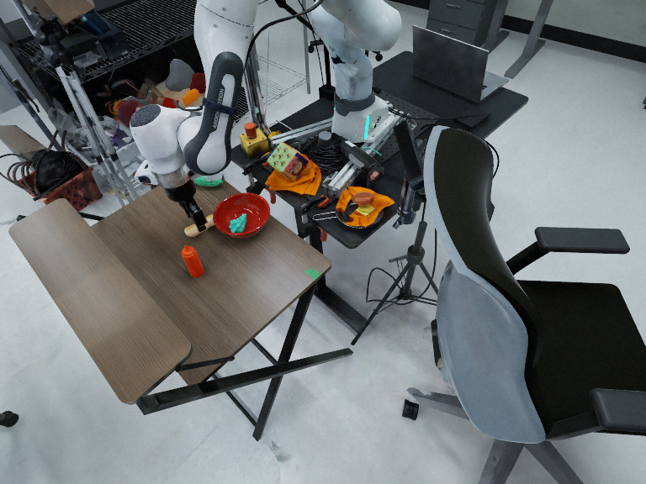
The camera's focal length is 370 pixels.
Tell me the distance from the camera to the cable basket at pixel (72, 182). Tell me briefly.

Maybe 77.0 inches.

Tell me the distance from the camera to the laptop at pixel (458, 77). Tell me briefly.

Maybe 54.4 inches.

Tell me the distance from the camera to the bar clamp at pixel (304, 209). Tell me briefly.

Maybe 41.5 inches.

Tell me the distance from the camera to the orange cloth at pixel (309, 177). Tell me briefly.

Maybe 45.3 inches.

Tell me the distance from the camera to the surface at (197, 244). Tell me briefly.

Maybe 41.4 inches.

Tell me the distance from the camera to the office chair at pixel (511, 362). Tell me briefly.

Maybe 25.3 inches.

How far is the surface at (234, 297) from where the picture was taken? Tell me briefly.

The surface at (234, 297) sits about 37.0 inches away.

